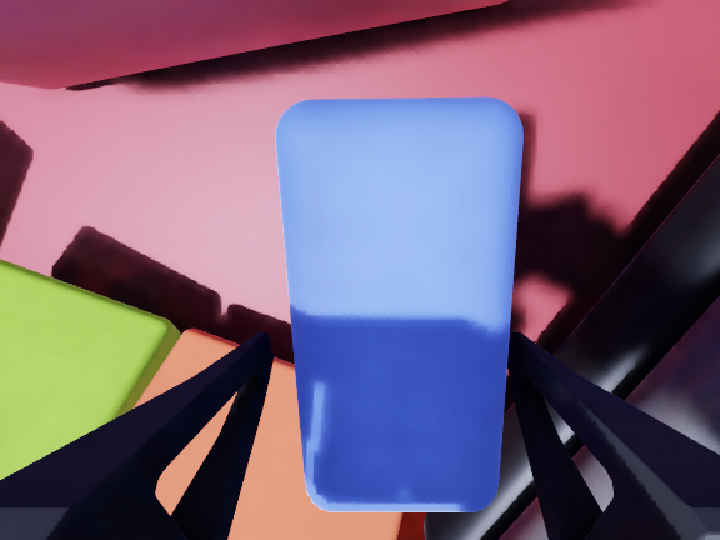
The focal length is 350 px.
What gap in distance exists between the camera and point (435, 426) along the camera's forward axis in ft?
0.38

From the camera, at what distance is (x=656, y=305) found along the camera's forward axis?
0.693ft

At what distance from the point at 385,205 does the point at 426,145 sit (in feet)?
0.07

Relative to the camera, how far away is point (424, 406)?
0.12 meters

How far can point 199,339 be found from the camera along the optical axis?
315 millimetres

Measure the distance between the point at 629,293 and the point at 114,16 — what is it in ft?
1.18

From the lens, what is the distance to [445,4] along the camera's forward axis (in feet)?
0.81

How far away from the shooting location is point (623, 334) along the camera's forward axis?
22.2 cm

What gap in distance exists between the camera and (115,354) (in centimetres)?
29.5

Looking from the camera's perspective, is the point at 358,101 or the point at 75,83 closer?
the point at 358,101

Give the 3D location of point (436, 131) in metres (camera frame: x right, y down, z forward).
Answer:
(0.022, -0.038, 0.095)

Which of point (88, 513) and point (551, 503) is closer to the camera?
point (88, 513)

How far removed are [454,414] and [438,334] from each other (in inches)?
1.17

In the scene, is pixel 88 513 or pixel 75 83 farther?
pixel 75 83

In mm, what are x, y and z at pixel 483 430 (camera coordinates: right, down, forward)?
(43, 55, 115)

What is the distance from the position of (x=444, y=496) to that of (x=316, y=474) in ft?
0.15

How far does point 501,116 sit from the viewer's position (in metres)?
0.09

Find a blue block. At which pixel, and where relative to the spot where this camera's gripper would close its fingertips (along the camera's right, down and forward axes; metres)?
(418,441), offset (0.009, 0.031, -0.012)
